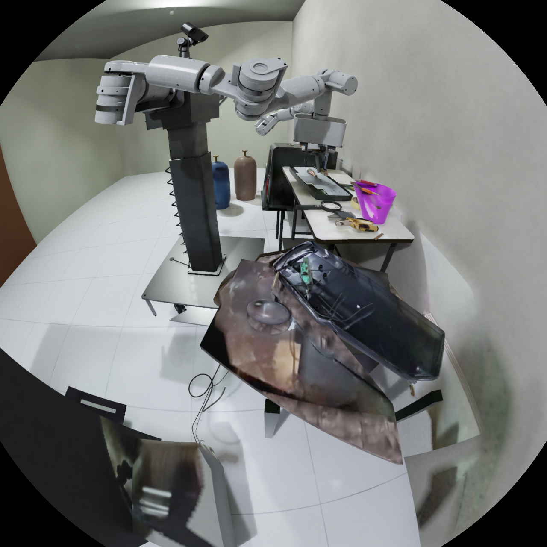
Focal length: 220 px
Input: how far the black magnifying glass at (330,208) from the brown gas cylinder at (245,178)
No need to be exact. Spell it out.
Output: one hundred seventy-six centimetres
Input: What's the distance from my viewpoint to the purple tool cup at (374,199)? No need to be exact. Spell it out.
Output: sixty-nine centimetres
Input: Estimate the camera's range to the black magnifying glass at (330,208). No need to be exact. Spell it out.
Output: seventy-eight centimetres
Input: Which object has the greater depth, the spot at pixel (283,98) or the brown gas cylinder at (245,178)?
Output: the brown gas cylinder at (245,178)
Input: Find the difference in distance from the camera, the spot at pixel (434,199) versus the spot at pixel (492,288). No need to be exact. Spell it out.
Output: twenty-one centimetres
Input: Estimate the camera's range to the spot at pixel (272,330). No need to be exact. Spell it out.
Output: forty-nine centimetres
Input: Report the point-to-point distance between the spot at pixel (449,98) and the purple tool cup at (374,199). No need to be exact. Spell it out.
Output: forty-eight centimetres
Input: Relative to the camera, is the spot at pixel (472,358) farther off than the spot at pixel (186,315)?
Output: no
